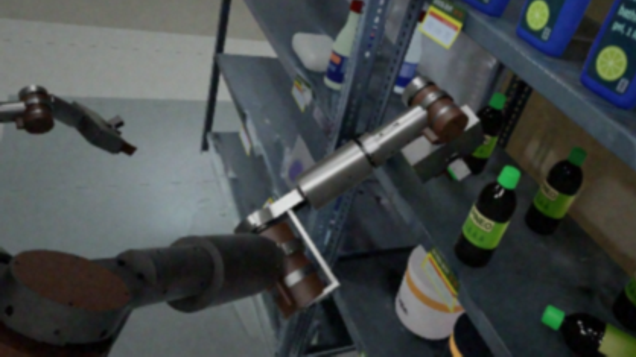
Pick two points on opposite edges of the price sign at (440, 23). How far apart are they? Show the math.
Actual size ≈ 6.7 cm
Opposite edges: (433, 39), (451, 3)
Apparent size = √((451 − 433)² + (39 − 3)²) = 40 px
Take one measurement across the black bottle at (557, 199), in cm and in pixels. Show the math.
Actual size ≈ 6.3 cm
Opposite edges: (538, 189), (568, 205)
Apparent size = √((568 − 538)² + (205 − 189)²) = 34 px
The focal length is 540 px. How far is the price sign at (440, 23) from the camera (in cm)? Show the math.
Depth = focal length × actual size / apparent size = 540 × 6.7 / 40 = 90.5 cm
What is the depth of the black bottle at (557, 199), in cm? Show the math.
Depth = focal length × actual size / apparent size = 540 × 6.3 / 34 = 100.1 cm
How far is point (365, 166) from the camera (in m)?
0.76
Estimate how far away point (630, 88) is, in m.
0.67
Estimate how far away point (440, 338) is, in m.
1.26
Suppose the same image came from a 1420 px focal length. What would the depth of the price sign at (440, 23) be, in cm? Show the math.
Depth = focal length × actual size / apparent size = 1420 × 6.7 / 40 = 237.8 cm
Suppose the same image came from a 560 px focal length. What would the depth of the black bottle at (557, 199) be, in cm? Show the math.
Depth = focal length × actual size / apparent size = 560 × 6.3 / 34 = 103.8 cm
